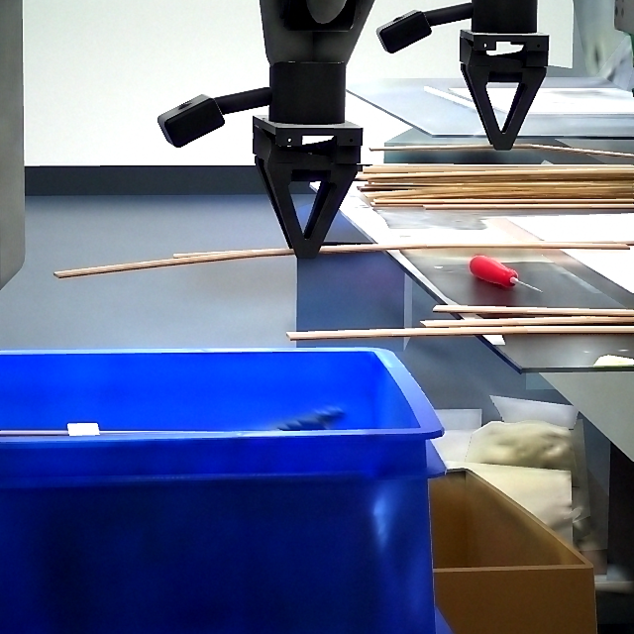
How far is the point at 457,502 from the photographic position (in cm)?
333.8

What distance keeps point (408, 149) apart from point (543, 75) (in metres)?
0.132

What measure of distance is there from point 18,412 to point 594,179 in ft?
2.393

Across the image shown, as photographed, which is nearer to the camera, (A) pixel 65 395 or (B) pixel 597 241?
(B) pixel 597 241

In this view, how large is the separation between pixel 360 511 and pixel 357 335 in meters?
0.833

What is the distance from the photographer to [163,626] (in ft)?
7.670

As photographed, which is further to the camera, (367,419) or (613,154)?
(367,419)

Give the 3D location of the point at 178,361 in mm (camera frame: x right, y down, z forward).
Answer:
(-149, 48, 2682)

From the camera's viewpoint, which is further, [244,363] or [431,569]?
[244,363]

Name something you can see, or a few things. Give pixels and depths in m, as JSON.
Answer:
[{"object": "brown stick", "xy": [604, 246], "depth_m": 1.894}]

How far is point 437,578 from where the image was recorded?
9.293 feet

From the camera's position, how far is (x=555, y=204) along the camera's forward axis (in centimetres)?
217.0

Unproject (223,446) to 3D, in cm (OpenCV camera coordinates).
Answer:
(-8.7, 12.0, 231.5)

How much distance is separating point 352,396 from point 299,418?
0.062 m

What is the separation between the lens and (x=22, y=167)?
196.2cm

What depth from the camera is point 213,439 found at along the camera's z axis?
90.36 inches

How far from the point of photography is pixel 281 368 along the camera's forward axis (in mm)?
2700

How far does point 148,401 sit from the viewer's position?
268.5 centimetres
